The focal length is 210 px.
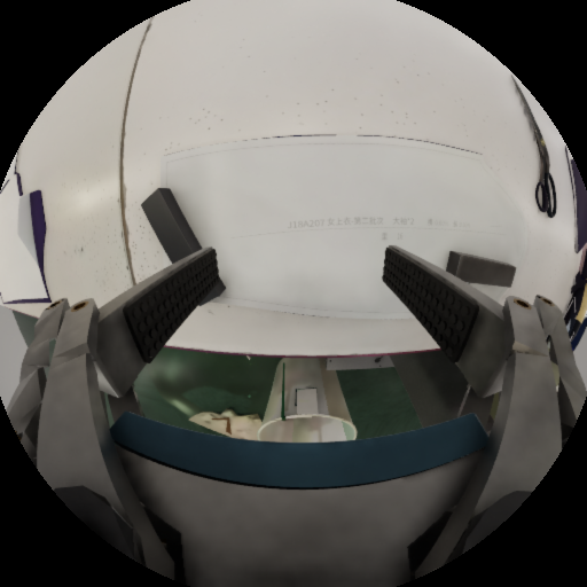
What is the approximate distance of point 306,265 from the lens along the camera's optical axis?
9.93 inches

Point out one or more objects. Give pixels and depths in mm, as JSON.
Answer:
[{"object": "black rectangular block", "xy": [161, 222], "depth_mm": 208}]

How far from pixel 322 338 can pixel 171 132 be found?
13.77 inches

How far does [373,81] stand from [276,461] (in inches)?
12.68

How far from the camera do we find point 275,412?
0.893 meters

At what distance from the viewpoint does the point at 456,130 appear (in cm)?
16.8

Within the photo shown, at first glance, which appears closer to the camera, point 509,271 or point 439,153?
point 439,153

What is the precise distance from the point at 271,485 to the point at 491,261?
0.351m

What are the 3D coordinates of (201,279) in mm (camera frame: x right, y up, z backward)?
(-44, 7, -96)

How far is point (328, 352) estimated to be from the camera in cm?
30.6

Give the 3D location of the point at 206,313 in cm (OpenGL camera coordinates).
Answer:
(-12.2, -2.8, -28.5)

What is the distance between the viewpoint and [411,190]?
0.210 metres

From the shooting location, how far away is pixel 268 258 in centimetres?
25.0

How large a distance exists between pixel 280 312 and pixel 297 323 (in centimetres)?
2.9

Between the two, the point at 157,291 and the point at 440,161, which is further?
the point at 440,161

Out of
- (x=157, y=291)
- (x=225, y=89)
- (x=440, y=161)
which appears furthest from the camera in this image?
(x=440, y=161)

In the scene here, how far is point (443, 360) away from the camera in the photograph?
0.494 meters

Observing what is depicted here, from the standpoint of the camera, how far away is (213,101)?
0.564 ft
